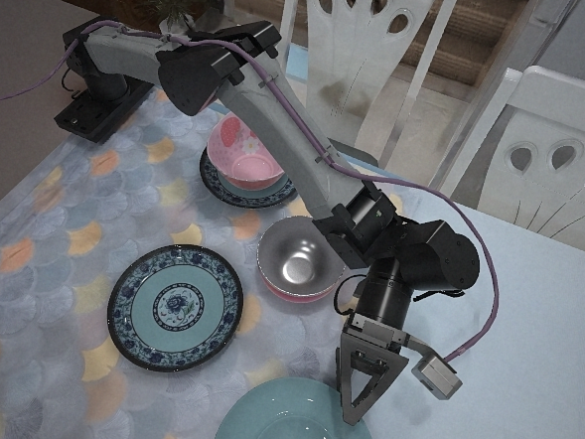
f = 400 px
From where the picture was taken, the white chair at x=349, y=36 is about 96 cm away.
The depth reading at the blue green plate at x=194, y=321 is 54 cm.
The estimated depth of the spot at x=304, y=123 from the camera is 41 cm.
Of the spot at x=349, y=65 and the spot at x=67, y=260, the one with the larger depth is the spot at x=349, y=65.
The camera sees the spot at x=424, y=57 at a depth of 92 cm.
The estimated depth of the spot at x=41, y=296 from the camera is 55 cm.
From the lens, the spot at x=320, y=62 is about 103 cm away.
